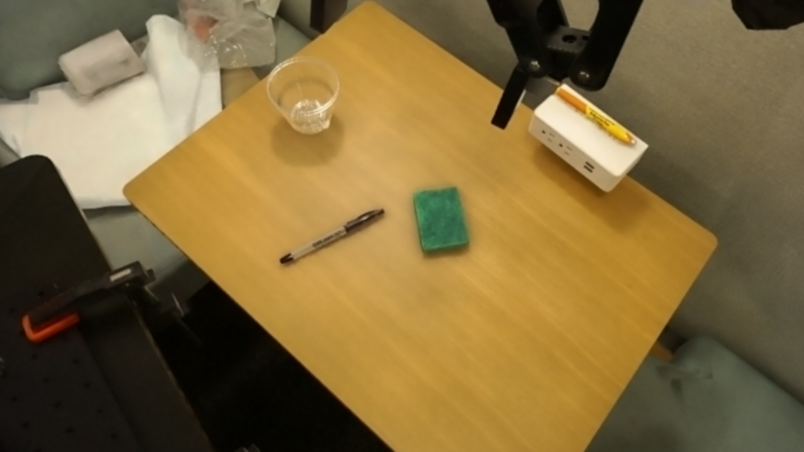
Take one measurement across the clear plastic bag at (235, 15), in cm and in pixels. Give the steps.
True span ≈ 19.1 cm
Endpoints: (181, 21), (275, 11)
Span in the image = √((275 - 181)² + (21 - 11)²) = 95 px
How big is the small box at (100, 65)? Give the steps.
True span ≈ 12.8 cm
Endpoints: (70, 82), (132, 48)
Span in the image = √((132 - 70)² + (82 - 48)²) = 71 px
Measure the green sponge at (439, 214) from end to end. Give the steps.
True span ≈ 8.4 cm
Endpoints: (435, 189), (446, 249)
Span in the image = √((446 - 435)² + (249 - 189)²) = 61 px
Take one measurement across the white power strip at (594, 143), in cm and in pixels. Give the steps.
True span ≈ 14.4 cm
Endpoints: (542, 103), (629, 170)
Span in the image = √((629 - 542)² + (170 - 103)²) = 110 px
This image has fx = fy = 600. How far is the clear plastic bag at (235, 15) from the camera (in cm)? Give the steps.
Distance = focal length · true span / span in the image = 600 · 19.1 / 95 = 120.6 cm
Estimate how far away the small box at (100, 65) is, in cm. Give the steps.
Distance = focal length · true span / span in the image = 600 · 12.8 / 71 = 108.2 cm
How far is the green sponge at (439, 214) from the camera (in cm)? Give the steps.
Distance = focal length · true span / span in the image = 600 · 8.4 / 61 = 82.6 cm
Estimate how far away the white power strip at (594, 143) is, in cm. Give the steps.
Distance = focal length · true span / span in the image = 600 · 14.4 / 110 = 78.5 cm
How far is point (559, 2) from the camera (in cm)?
23.0
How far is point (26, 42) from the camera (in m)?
1.086
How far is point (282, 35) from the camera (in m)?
1.325
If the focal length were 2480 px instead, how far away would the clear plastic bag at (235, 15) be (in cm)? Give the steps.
Distance = focal length · true span / span in the image = 2480 · 19.1 / 95 = 498.6 cm
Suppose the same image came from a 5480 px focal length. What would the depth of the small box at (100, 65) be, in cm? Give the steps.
Distance = focal length · true span / span in the image = 5480 · 12.8 / 71 = 987.9 cm
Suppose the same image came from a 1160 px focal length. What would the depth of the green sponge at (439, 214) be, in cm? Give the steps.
Distance = focal length · true span / span in the image = 1160 · 8.4 / 61 = 159.7 cm
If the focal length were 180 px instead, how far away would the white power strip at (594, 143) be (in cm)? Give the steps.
Distance = focal length · true span / span in the image = 180 · 14.4 / 110 = 23.6 cm
